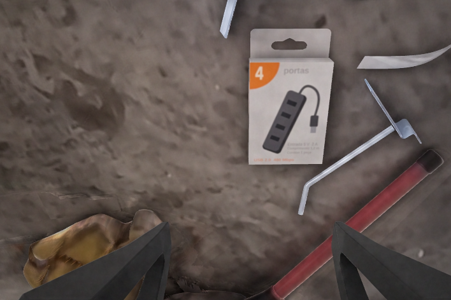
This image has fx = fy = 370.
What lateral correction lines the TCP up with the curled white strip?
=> right: 10.2 centimetres
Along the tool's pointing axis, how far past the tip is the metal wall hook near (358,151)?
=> 13.8 centimetres
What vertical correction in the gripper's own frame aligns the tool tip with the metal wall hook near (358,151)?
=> down: 2.5 centimetres
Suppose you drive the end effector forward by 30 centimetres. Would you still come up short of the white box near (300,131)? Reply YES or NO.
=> NO
